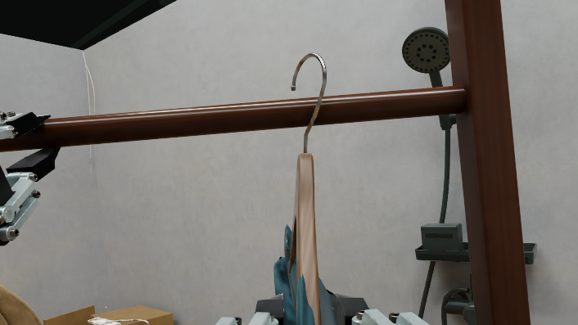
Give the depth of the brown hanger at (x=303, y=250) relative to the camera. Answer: 0.25 m
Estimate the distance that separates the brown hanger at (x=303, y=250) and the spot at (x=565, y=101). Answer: 0.97 m
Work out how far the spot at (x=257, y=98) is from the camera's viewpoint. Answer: 1.54 m
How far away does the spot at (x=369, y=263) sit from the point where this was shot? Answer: 1.25 m
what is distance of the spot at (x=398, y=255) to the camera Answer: 1.19 m
